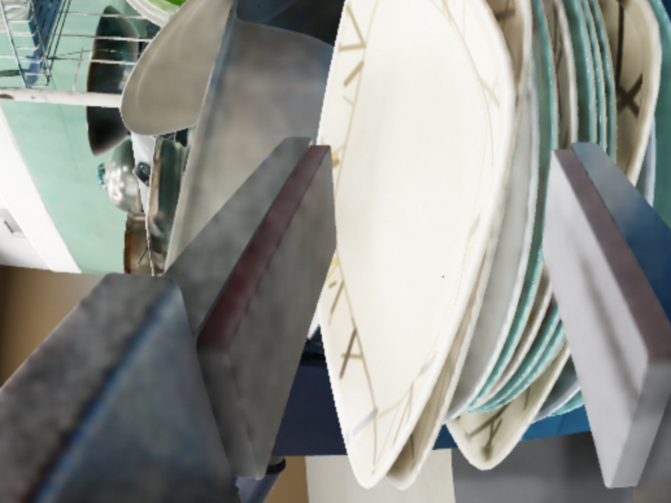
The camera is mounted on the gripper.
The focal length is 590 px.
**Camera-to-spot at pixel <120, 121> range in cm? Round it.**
112 cm

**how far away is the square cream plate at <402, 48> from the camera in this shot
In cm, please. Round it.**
26 cm

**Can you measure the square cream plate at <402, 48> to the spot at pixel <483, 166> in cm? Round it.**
13 cm

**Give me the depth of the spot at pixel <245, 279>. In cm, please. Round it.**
6 cm

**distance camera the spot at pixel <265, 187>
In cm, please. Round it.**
7 cm

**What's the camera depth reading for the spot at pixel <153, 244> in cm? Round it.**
96 cm

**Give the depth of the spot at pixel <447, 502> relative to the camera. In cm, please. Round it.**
164 cm

